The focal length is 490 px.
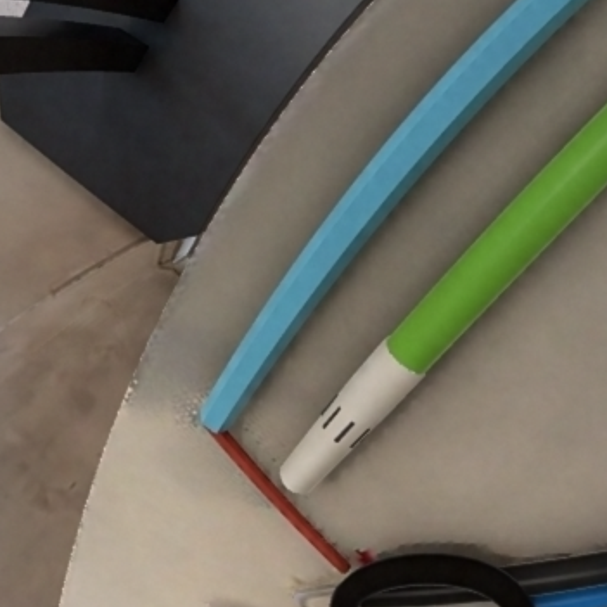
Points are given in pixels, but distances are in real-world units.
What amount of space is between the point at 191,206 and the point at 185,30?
297 millimetres

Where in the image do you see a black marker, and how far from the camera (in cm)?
(590, 569), 8.7 cm

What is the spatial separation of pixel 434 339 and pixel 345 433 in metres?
0.025

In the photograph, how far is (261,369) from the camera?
9.3cm

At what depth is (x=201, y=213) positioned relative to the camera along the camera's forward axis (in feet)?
2.669

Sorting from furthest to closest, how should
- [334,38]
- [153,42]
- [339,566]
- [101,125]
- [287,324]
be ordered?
1. [101,125]
2. [153,42]
3. [334,38]
4. [339,566]
5. [287,324]

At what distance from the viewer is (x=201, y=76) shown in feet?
2.394

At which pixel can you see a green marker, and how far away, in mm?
(604, 153), 59 mm

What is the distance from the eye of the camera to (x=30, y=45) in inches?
19.69

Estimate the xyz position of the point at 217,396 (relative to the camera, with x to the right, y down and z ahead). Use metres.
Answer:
(-0.018, 0.018, 0.097)

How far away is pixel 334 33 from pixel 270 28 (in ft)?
0.327

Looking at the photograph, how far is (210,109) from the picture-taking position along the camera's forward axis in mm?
746

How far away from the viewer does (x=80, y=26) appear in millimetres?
620

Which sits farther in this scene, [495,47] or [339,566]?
[339,566]

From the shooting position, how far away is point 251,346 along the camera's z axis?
9.0 centimetres

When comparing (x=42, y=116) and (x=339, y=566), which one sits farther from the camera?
(x=42, y=116)

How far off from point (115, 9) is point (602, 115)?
734mm

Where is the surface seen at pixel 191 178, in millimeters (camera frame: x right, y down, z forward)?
(-194, -208, 796)

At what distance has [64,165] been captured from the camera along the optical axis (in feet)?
2.801
